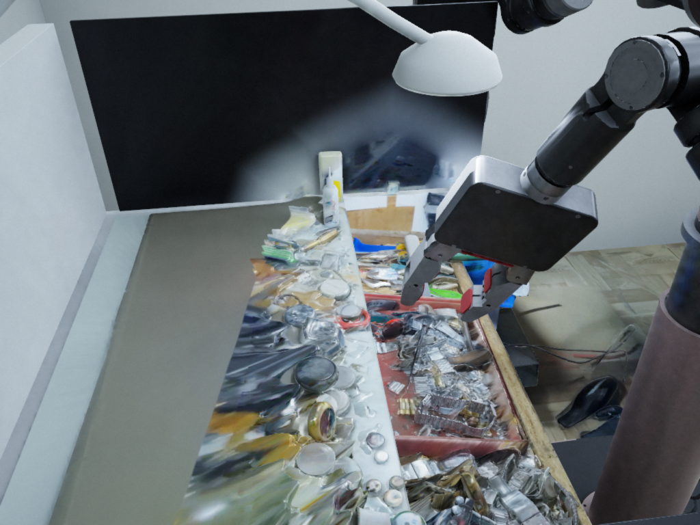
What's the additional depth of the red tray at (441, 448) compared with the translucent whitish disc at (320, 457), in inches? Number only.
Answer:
4.6
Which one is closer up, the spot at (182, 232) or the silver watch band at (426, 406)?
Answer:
silver watch band at (426, 406)
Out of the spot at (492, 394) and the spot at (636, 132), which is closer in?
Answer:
spot at (492, 394)
